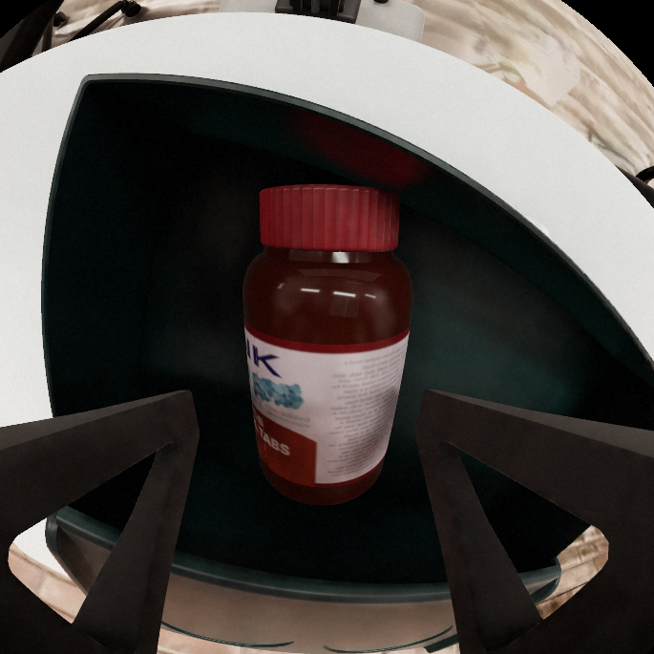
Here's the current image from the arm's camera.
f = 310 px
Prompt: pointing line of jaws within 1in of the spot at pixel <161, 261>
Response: no

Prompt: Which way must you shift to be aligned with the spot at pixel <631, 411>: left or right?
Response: right

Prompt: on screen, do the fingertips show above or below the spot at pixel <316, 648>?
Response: above

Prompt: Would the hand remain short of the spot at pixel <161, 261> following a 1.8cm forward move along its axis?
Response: yes

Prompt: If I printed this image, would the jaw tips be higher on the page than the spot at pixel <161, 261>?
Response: no

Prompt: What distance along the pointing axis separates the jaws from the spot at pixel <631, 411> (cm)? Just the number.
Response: 1.1

